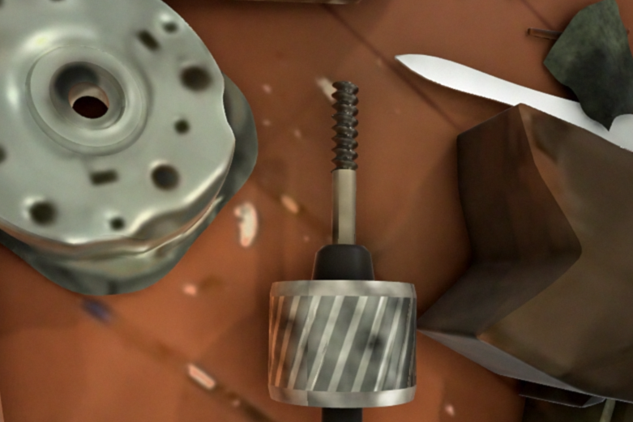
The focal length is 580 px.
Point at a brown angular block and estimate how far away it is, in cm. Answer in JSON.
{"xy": [583, 327], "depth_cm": 15.6}
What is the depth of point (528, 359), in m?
0.159
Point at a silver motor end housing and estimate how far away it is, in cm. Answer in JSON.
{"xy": [61, 46], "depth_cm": 14.2}
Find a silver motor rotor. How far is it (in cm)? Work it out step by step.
Location: (317, 325)
Endpoints: (269, 330), (416, 330)
Apparent span = 416 - 269 = 147 px
True span ≈ 4.0 cm
Distance = focal length × true span / apparent span = 580 × 4.0 / 147 = 15.8 cm
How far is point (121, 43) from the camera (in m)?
0.148
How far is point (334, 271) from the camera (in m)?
0.160
